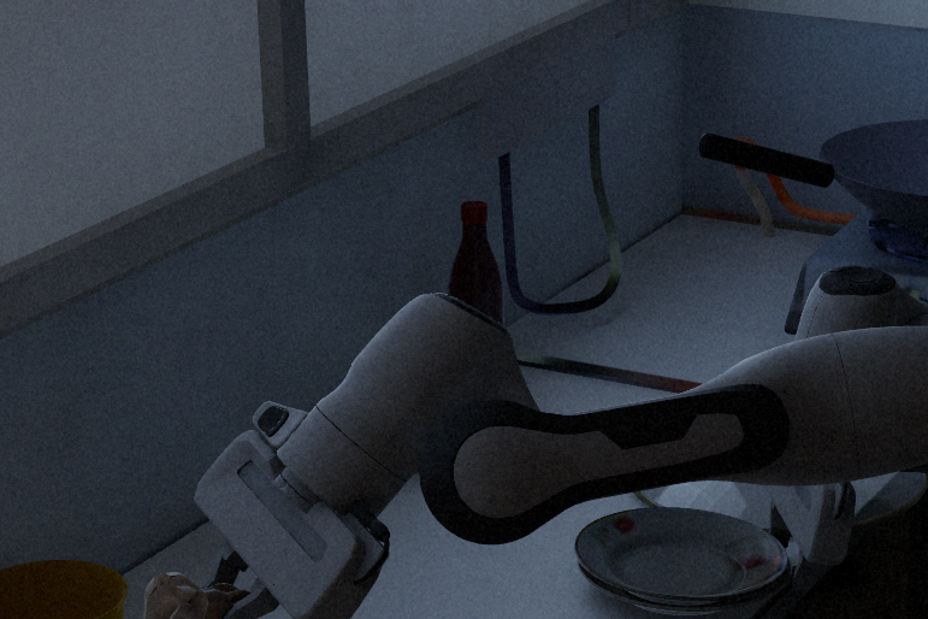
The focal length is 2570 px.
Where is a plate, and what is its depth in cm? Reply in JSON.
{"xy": [626, 542], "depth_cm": 248.7}
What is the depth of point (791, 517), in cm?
241.3
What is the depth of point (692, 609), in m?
2.35
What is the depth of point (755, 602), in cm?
236.8
